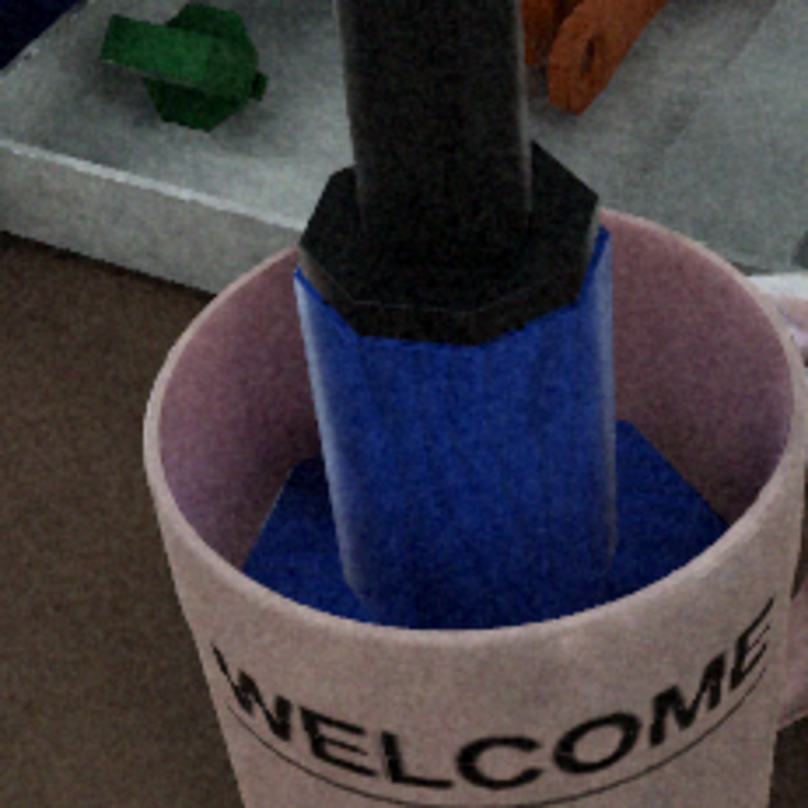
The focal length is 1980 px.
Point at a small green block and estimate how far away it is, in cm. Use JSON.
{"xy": [208, 43], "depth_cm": 42.3}
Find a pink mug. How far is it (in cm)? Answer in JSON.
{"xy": [480, 785], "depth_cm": 23.3}
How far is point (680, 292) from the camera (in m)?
0.26
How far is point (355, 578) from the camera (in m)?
0.26
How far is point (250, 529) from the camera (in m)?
0.28
